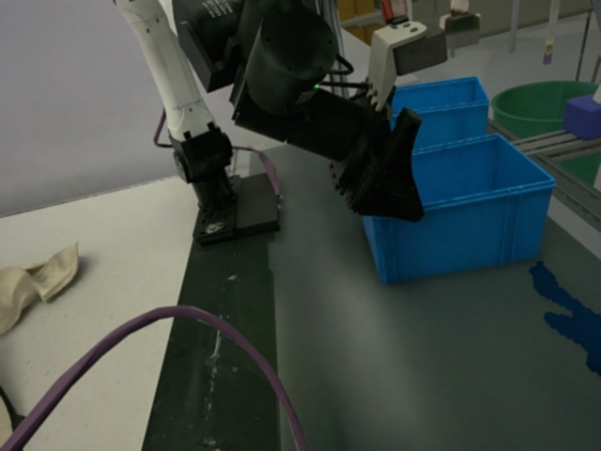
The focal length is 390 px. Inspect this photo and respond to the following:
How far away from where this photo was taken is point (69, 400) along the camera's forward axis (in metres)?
0.44

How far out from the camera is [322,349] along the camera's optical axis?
0.42 metres

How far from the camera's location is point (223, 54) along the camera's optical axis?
0.32m

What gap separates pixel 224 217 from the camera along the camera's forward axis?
645 millimetres

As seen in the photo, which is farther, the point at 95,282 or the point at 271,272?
the point at 95,282

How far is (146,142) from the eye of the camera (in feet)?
3.08

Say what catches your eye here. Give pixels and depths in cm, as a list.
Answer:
- blue bin (485, 210): 42.6 cm
- crumpled blue cloth (590, 336): 36.9 cm

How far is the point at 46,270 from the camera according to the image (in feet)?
2.10

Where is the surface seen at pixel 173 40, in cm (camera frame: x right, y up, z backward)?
(-17.0, 24.7, -51.8)

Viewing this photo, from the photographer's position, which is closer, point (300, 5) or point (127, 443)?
point (300, 5)

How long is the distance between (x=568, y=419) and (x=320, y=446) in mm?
207

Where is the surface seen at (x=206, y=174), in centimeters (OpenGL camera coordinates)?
(-15.5, 8.4, -63.9)

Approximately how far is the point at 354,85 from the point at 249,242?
0.33m

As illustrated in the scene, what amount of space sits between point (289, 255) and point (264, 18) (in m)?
0.36

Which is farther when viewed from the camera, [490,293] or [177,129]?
[177,129]

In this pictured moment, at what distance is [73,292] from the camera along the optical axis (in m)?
0.61

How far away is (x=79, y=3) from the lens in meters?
0.77

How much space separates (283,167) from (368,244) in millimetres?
332
